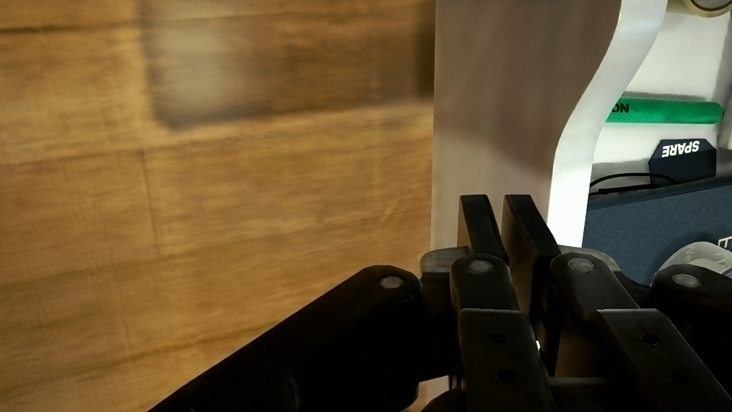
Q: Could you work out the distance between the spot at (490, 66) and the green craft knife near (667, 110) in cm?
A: 12.0
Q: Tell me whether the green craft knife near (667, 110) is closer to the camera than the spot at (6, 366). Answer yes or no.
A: Yes
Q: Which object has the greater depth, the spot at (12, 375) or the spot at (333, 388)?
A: spot at (12, 375)
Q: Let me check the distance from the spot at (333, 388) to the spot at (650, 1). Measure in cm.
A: 13.1
